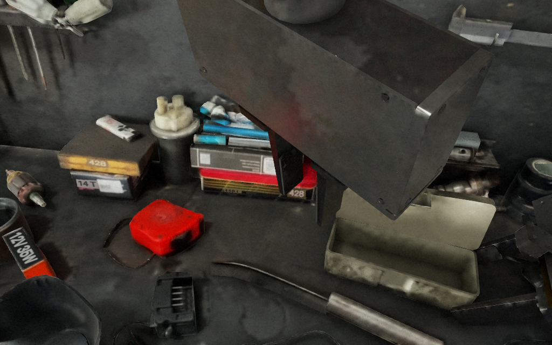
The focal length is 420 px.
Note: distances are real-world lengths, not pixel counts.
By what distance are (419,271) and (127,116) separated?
18.04 inches

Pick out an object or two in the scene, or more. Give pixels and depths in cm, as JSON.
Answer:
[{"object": "grey metal rod", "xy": [332, 304], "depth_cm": 45.2}, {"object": "small black orange box", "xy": [29, 263], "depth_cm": 43.1}, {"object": "red rounded block", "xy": [173, 228], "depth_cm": 50.4}]

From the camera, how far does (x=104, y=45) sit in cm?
55.6

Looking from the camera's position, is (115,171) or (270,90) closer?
(270,90)

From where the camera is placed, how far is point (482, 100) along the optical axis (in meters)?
0.559

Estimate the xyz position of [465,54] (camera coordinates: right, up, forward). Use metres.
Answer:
(0.074, 0.046, 0.164)

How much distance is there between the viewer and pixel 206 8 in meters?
0.222

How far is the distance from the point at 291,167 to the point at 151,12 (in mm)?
326

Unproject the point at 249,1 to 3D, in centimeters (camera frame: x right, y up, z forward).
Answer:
(-1.2, 7.9, 19.4)

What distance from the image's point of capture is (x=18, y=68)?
0.587 meters

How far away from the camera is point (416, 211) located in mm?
489

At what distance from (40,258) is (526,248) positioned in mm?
495

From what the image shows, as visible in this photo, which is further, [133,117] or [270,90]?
[133,117]

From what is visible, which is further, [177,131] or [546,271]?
[177,131]

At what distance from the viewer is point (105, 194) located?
57.8 centimetres

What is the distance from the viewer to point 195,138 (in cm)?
56.6

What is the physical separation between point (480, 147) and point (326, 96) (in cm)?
49.5

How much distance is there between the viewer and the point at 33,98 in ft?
2.018
